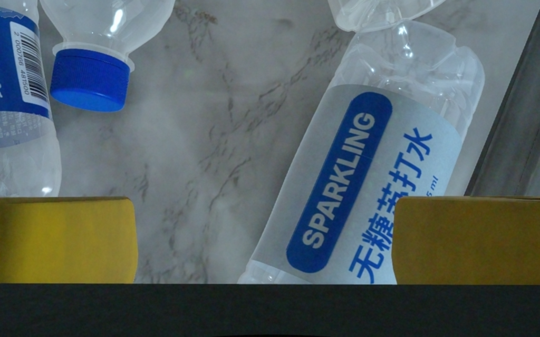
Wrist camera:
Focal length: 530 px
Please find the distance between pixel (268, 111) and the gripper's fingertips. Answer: around 0.152 meters
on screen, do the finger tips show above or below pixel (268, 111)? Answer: below
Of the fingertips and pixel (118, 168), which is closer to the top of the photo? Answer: pixel (118, 168)
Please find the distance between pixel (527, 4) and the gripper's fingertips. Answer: around 0.246 meters
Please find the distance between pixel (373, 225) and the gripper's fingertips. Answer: around 0.089 meters
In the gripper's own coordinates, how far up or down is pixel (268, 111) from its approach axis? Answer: 0.010 meters down
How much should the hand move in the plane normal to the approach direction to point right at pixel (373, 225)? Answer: 0.037 meters right, then 0.033 meters down
